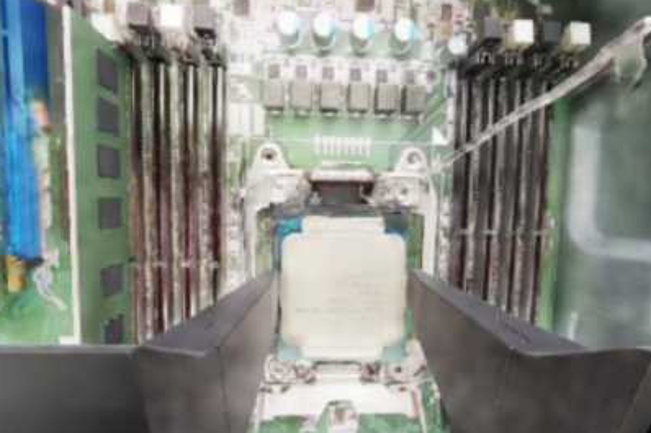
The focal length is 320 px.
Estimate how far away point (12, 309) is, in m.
0.123
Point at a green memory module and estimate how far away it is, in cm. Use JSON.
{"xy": [103, 193], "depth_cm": 10.0}
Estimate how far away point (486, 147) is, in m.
0.123
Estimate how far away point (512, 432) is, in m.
0.060
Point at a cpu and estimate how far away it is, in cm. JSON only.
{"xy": [347, 281], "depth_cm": 11.0}
